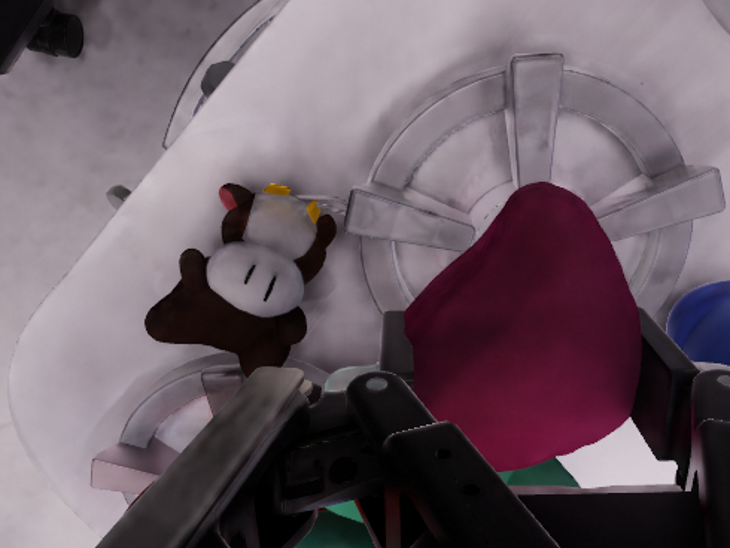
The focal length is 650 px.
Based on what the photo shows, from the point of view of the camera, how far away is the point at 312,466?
0.116 metres

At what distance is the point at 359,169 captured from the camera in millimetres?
254

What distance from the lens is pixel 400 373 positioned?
13.2 cm

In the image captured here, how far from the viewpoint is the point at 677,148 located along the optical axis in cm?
23.3

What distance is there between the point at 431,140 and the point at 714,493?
6.83 inches

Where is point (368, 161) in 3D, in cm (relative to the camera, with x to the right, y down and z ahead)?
(0.2, -4.3, 25.3)

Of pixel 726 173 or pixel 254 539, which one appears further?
pixel 726 173

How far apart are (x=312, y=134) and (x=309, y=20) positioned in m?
0.040

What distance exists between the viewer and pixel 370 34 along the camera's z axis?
234 millimetres

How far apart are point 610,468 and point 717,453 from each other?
0.779 feet

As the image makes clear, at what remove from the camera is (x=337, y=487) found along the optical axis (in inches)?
4.76

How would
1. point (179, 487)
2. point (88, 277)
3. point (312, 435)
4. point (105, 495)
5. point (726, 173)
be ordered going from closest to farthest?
point (179, 487) → point (312, 435) → point (726, 173) → point (88, 277) → point (105, 495)

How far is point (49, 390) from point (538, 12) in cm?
26.4

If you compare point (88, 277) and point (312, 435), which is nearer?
point (312, 435)

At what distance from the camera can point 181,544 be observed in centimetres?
8.0

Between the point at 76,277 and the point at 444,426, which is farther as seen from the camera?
the point at 76,277

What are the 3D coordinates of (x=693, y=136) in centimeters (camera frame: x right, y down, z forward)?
(12.5, -5.2, 24.2)

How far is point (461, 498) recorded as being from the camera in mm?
85

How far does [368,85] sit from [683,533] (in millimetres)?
193

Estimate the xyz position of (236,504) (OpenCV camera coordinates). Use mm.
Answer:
(-19, 34, 95)

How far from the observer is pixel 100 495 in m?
0.328

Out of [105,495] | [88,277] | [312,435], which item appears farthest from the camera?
[105,495]

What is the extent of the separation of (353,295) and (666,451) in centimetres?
16.2
